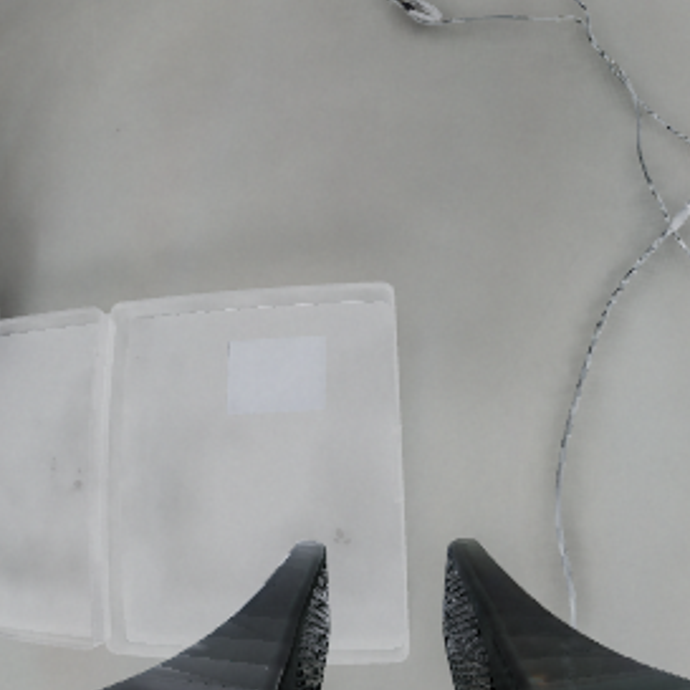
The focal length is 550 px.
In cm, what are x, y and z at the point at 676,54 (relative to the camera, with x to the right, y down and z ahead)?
(15.4, -14.7, 20.9)

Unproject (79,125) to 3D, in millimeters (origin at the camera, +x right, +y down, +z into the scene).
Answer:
(-117, -101, 214)

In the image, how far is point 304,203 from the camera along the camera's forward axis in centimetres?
19.0

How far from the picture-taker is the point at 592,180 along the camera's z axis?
7.34 inches

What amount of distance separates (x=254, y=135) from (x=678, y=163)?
0.17m

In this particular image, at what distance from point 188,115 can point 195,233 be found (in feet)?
0.20

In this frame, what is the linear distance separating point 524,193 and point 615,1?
147 millimetres

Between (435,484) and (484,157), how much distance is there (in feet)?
0.39

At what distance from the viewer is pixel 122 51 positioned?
227 mm

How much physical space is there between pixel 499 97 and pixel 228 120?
0.11m

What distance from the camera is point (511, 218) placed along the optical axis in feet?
0.60

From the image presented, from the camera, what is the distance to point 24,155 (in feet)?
0.70

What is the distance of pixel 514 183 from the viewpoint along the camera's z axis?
18.7cm

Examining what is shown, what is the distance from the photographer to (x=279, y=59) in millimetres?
214

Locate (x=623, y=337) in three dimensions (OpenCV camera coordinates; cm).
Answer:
(9.2, -0.5, 16.7)

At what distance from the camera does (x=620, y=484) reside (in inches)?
6.01

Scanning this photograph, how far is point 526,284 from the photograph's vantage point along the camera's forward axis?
0.17 m

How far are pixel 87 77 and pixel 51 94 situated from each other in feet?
0.06
